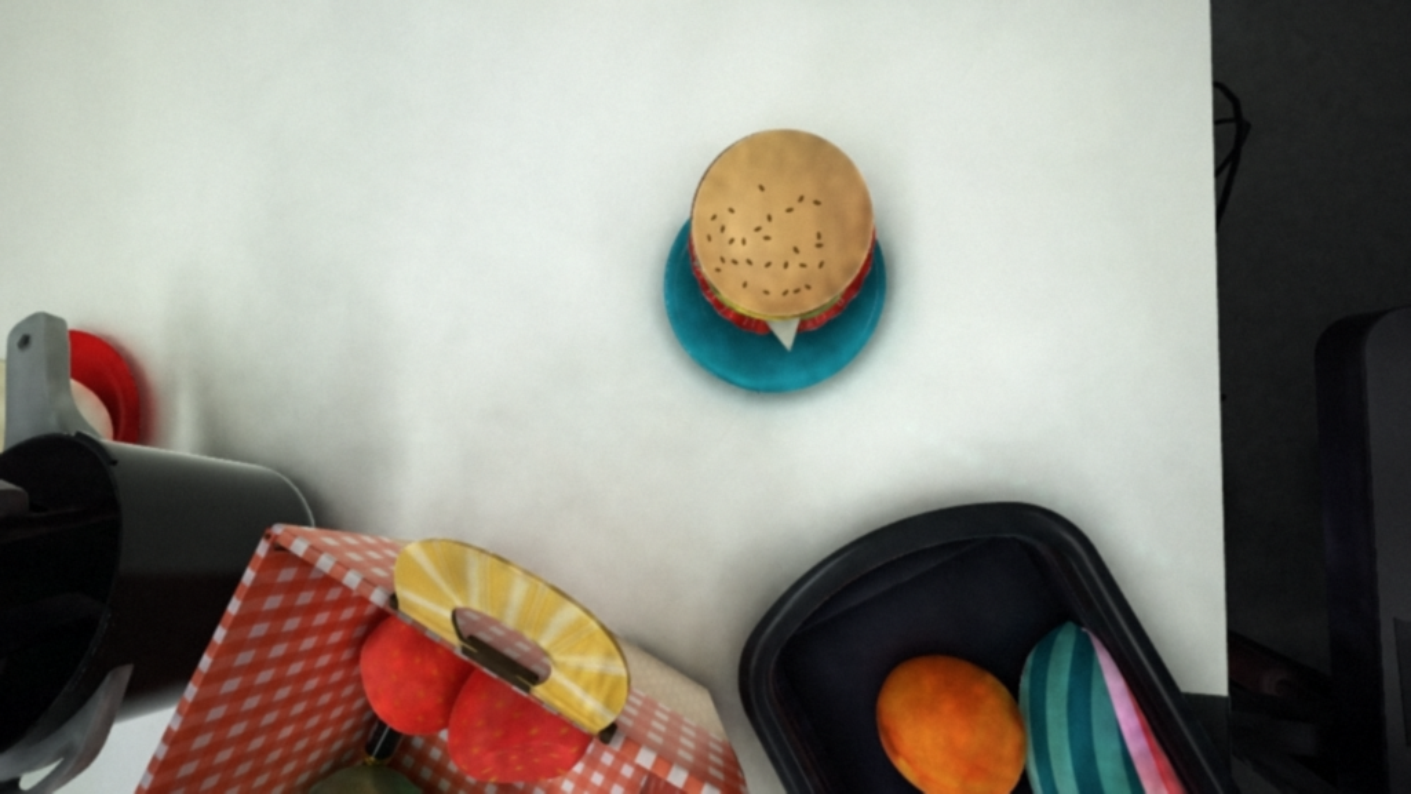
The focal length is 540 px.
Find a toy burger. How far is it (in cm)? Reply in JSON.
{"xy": [784, 217], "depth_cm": 18.6}
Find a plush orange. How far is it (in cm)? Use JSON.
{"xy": [948, 739], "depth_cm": 20.2}
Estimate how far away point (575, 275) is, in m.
0.267
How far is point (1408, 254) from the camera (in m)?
0.910
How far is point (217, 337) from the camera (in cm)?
29.0
